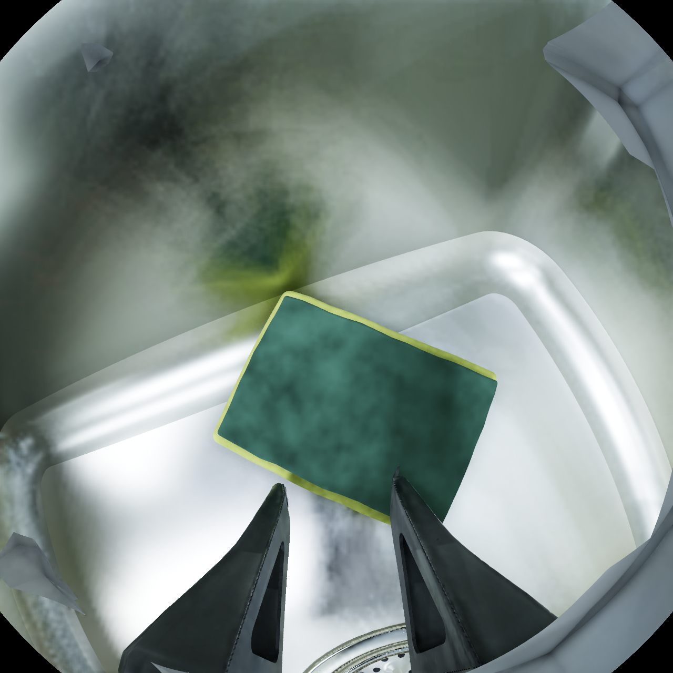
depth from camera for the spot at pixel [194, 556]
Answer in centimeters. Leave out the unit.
10

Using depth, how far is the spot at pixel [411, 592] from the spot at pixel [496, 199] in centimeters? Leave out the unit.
18

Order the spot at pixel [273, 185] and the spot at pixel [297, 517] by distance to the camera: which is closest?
spot at pixel [273, 185]

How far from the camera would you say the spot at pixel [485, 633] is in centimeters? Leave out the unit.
3

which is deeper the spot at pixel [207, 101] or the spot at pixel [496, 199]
spot at pixel [496, 199]

